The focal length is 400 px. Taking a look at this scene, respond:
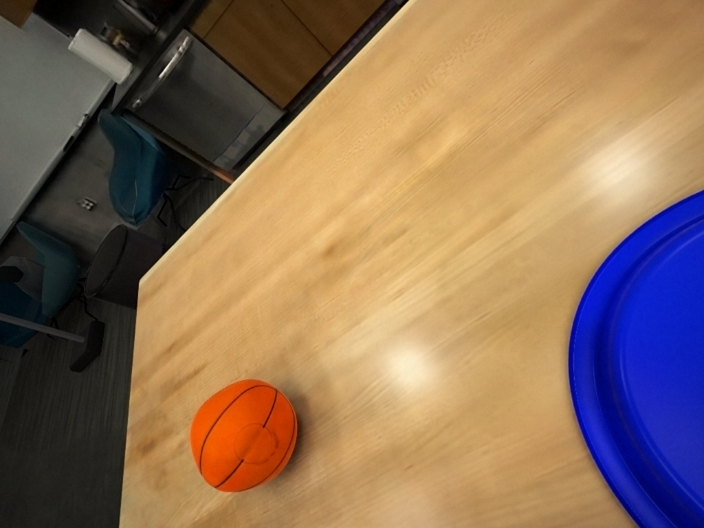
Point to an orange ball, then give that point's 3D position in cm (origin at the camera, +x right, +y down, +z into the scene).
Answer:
[252, 421], at (-7.7, 12.2, 30.6)

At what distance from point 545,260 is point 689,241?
8.1cm

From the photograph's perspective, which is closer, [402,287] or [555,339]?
[555,339]

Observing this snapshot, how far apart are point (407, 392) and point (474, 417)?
0.181 ft

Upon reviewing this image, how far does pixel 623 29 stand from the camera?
30.1cm

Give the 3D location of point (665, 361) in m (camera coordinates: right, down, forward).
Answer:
(0.153, 0.048, 0.194)

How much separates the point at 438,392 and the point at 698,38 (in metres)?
0.297

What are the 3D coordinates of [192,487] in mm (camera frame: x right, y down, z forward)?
(-170, 237, 421)

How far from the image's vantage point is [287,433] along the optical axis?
32.1 cm

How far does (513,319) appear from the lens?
0.274m

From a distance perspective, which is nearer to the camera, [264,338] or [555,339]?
[555,339]

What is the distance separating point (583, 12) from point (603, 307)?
10.00 inches

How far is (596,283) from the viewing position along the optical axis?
0.812 feet

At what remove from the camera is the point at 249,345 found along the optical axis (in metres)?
0.448

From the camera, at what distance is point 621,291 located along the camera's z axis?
231 millimetres

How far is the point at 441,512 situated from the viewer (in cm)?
25.8

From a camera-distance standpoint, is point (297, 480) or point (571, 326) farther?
point (297, 480)

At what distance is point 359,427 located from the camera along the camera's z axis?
0.319 metres
